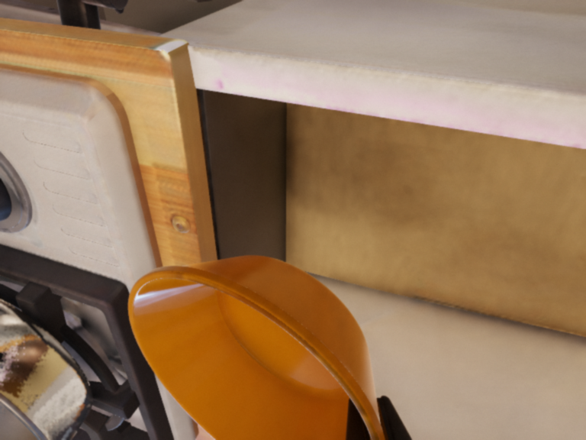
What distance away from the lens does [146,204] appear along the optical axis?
0.513ft

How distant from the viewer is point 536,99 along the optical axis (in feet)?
0.338

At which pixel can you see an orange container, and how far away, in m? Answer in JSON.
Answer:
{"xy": [243, 321], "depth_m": 0.141}

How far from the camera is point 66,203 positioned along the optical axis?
155 millimetres

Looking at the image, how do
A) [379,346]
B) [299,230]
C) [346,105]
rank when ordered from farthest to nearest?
1. [299,230]
2. [379,346]
3. [346,105]

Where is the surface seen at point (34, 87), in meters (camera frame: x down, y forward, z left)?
(-0.041, 0.134, 0.080)

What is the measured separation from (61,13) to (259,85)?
127mm

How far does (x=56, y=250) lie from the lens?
176 mm

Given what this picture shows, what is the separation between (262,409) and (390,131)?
13.4cm

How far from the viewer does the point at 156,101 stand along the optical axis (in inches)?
5.12

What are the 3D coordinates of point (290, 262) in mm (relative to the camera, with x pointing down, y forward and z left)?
(27, 279, 2)

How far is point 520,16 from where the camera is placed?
0.537ft

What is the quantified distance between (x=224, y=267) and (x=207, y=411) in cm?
6.8

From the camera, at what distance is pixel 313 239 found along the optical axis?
261 mm

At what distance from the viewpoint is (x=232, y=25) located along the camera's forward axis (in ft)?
0.481

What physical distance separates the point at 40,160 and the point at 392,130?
14.6cm

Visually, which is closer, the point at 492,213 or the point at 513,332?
the point at 492,213

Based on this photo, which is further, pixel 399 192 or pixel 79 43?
pixel 399 192
